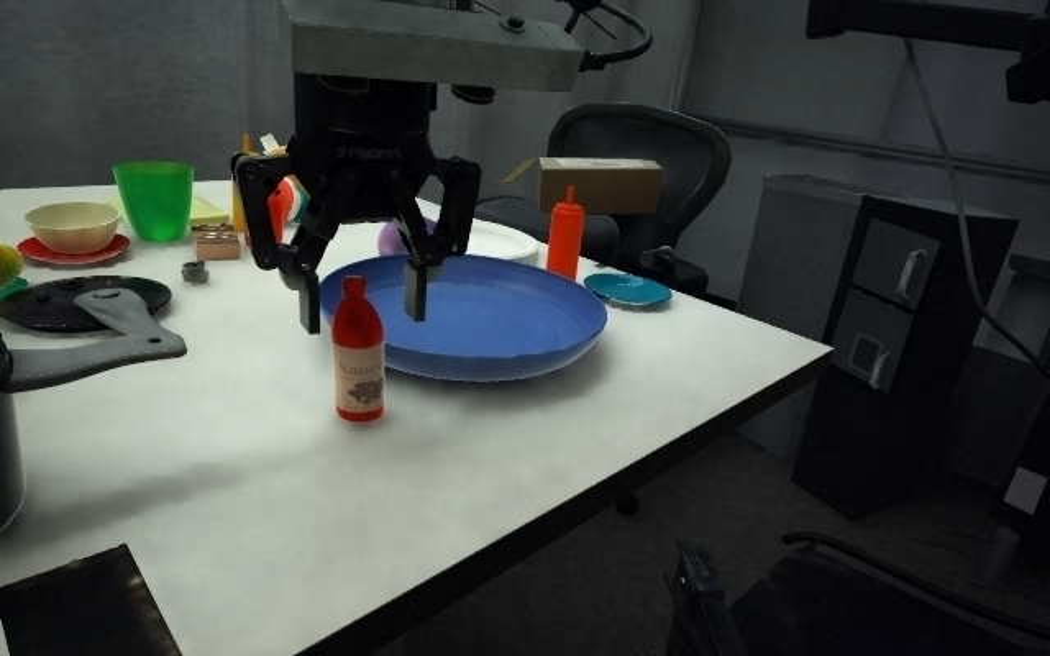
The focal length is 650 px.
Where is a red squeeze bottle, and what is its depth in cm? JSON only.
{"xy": [565, 251], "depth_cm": 69.7}
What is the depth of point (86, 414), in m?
0.41
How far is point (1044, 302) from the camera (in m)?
1.59
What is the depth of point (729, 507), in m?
1.68
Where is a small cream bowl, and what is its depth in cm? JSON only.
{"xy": [61, 223], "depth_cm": 67.9}
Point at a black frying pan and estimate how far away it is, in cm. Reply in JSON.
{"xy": [105, 307], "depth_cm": 50.6}
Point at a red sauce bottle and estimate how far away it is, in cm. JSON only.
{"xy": [363, 374], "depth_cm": 41.1}
